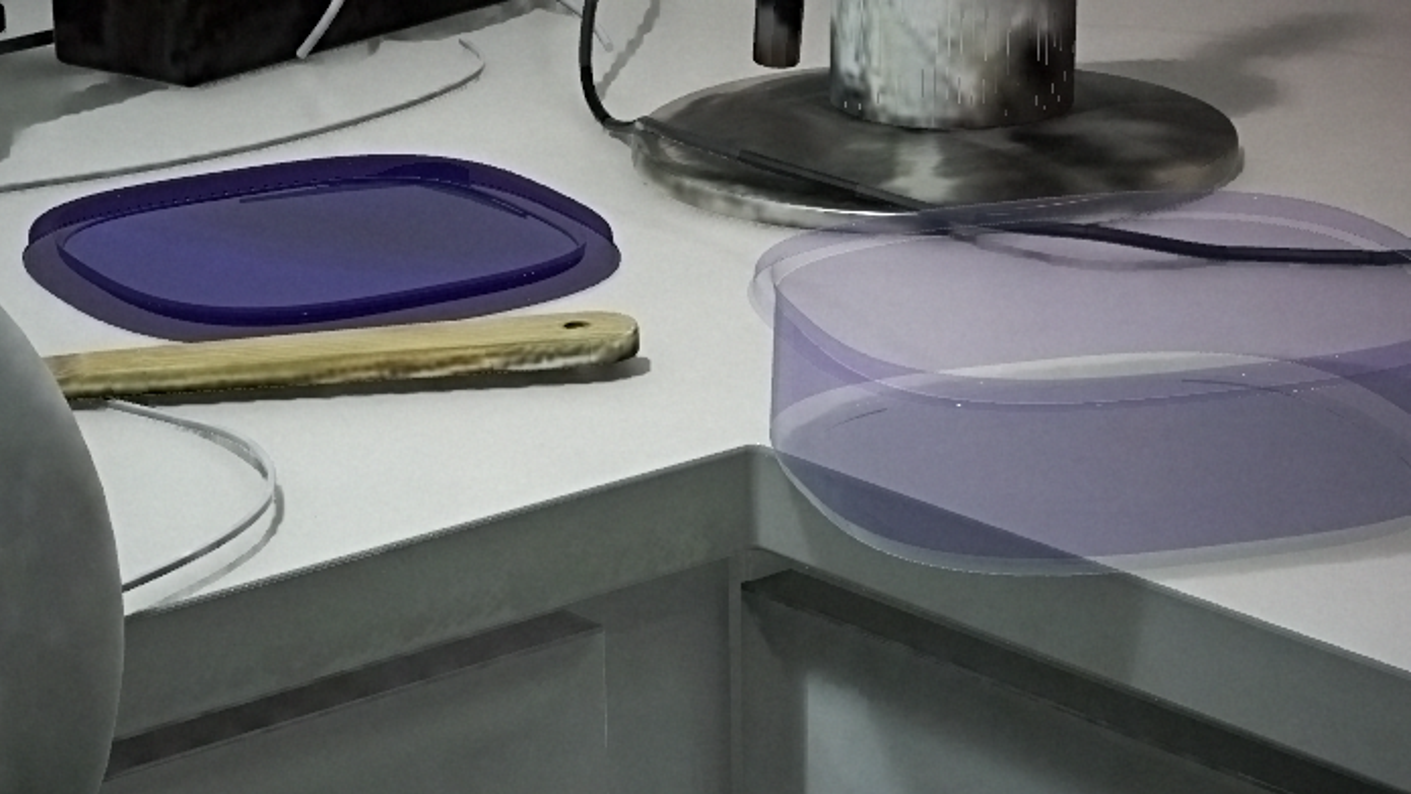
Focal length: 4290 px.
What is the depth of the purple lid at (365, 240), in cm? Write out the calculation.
Real span: about 18.0 cm
Opposite edges: (26, 270), (604, 220)
Apparent span = sqrt((604 - 26)^2 + (270 - 220)^2) = 580 px
Distance from the camera = focal length * real span / apparent span = 4290 * 18.0 / 580 = 133.1 cm
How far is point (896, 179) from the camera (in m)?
1.37
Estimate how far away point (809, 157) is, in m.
1.39
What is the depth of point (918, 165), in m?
1.38
